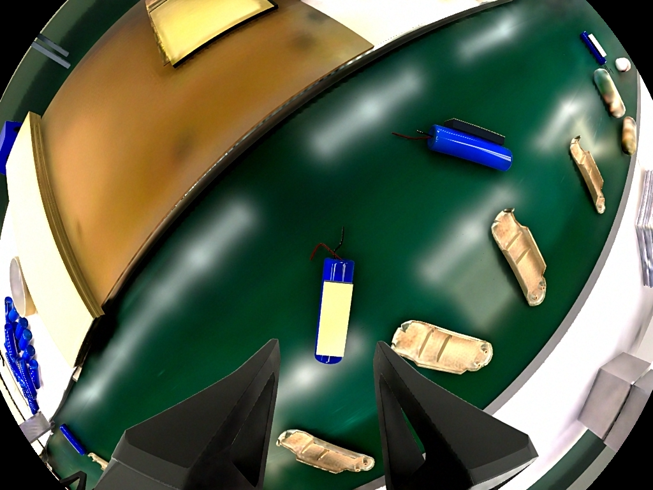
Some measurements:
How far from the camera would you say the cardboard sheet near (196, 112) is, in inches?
5.5 in
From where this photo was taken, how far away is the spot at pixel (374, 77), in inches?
6.1 in
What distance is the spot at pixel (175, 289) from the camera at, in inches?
6.3 in
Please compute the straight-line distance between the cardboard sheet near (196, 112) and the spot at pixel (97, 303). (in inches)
7.1 in
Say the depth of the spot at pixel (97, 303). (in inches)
5.6 in
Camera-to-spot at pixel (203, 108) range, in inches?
5.4 in
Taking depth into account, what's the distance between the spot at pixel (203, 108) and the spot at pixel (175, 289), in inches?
5.3 in
